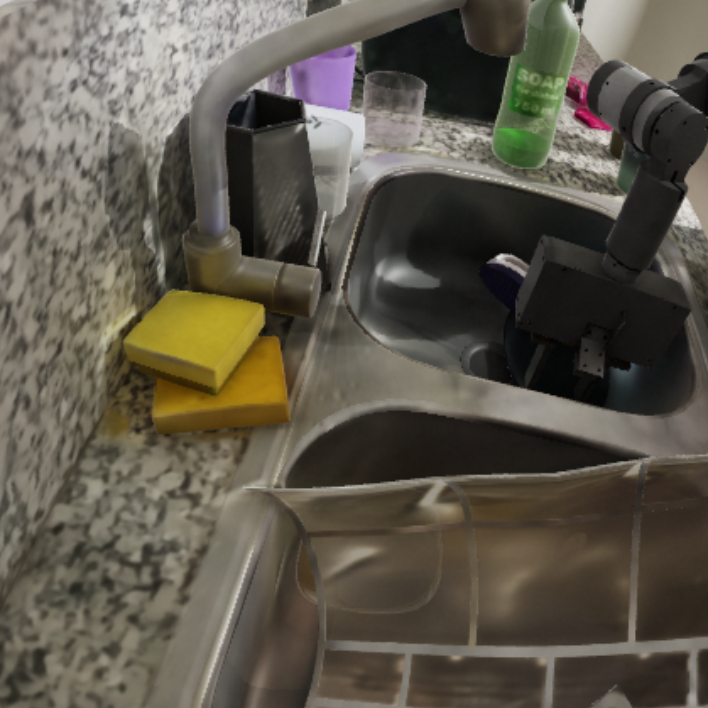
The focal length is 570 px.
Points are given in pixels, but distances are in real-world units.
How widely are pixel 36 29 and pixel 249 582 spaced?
1.172 feet

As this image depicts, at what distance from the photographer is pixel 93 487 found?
0.37m

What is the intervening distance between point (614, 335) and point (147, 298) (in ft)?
1.40

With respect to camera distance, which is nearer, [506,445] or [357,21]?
[357,21]

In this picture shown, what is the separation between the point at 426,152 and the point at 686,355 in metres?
0.43

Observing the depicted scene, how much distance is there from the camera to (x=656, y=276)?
503 mm

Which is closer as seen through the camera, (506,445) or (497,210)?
(506,445)

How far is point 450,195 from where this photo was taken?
0.75m

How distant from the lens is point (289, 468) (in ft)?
1.34

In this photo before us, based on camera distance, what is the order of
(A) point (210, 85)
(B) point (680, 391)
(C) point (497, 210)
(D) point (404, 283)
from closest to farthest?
(A) point (210, 85)
(B) point (680, 391)
(C) point (497, 210)
(D) point (404, 283)

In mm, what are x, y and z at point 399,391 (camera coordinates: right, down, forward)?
(38, 30, 468)

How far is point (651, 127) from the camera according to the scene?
39.6cm

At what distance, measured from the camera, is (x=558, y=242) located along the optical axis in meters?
0.51

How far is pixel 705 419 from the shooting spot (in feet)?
1.60

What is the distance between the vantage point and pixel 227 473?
39.6 centimetres

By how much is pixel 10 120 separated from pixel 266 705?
470 mm

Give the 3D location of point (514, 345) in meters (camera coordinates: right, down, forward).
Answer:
(0.216, -0.013, 0.747)
